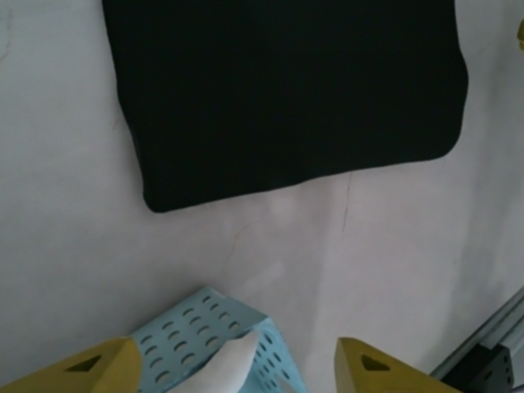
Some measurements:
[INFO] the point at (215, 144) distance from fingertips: 15 cm.
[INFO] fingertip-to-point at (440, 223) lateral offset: 19 cm to the right.
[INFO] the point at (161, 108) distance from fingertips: 16 cm.
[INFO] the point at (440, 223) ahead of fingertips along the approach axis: 25 cm.
